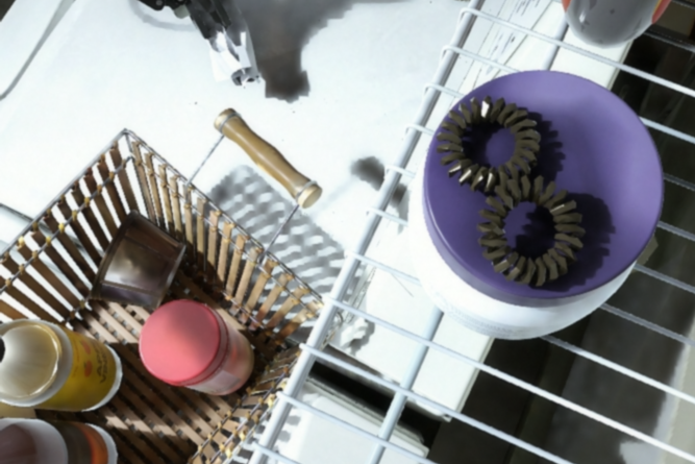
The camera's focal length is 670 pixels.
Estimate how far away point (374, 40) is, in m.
0.711
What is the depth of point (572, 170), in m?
0.249
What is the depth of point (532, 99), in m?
0.259
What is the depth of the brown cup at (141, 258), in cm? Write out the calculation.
Physical size ≈ 7.5 cm
Edges: (122, 303), (157, 224)
Size in pixels = √((157 - 122)² + (303 - 224)²) = 86 px
Distance from the camera = focal length × physical size / size in pixels = 670 × 7.5 / 86 = 58.4 cm
